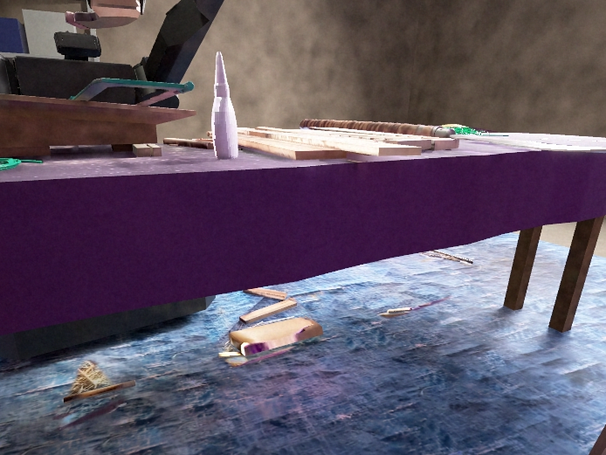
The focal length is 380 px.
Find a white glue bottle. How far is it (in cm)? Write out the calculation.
Location: (225, 137)
Endpoints: (219, 65), (226, 159)
Size in the image = sqrt((226 - 219)^2 + (159 - 65)^2) = 94 px
Real size: about 11.1 cm
Depth = focal length * real size / size in the image = 380 * 11.1 / 94 = 44.9 cm
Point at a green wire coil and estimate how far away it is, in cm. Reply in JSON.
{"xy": [7, 166], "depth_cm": 36.2}
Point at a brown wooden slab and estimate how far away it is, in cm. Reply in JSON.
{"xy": [6, 129], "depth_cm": 48.9}
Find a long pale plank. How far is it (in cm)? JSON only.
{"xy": [353, 144], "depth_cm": 46.9}
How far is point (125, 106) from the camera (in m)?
0.500
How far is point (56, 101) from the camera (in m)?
0.456
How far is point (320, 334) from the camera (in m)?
1.099
